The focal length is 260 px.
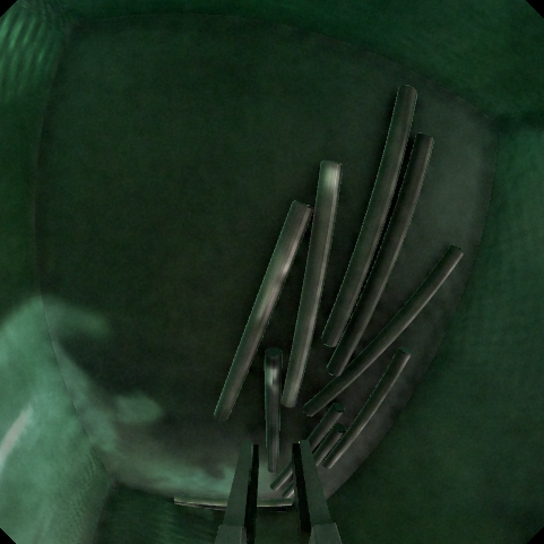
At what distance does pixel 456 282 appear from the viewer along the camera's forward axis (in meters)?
0.086

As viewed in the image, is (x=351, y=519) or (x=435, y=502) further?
(x=351, y=519)

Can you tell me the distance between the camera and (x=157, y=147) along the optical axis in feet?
0.206

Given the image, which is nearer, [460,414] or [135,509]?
[460,414]

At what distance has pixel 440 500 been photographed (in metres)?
0.063

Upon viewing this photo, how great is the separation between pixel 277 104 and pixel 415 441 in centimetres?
15.1

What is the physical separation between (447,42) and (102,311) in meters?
0.140

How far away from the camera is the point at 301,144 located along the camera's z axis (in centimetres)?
6.7

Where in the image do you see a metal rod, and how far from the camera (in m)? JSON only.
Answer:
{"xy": [270, 386], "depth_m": 0.086}

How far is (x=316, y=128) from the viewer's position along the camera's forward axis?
0.215 feet

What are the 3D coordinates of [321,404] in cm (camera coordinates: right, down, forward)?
(2.0, 5.3, 9.2)

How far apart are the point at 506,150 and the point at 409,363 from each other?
10.0 centimetres

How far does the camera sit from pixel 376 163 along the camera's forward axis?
0.229ft

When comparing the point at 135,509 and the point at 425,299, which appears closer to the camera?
the point at 425,299

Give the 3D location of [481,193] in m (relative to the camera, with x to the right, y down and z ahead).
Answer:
(0.082, -0.031, 0.074)

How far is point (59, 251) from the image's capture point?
0.069 metres

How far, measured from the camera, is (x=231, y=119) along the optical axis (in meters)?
0.063

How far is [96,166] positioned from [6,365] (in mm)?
78
